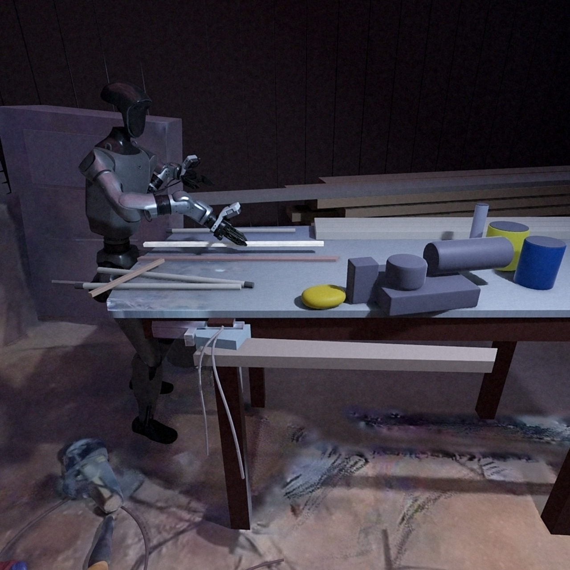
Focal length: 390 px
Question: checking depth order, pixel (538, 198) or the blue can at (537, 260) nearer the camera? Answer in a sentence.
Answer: Looking at pixel (538, 198) and the blue can at (537, 260), what sits nearer the lens is the blue can at (537, 260).

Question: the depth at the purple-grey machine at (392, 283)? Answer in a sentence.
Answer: In camera coordinates, the purple-grey machine at (392, 283) has a depth of 87.0 cm.

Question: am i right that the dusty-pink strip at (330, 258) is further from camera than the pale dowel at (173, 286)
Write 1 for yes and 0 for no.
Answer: 1

